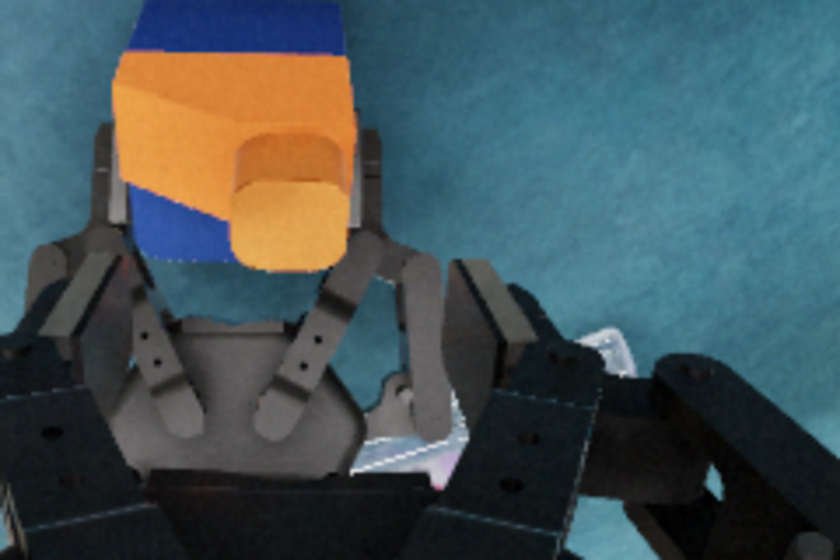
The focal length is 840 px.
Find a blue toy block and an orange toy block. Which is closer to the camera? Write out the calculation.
Blue toy block: pixel (190, 19), depth ≈ 25.3 cm
Orange toy block: pixel (292, 194), depth ≈ 19.1 cm
Comparison: 19.1 < 25.3
Closer to the camera: orange toy block
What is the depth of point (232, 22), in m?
0.251
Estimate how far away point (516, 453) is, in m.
0.080
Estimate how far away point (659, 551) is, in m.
0.100
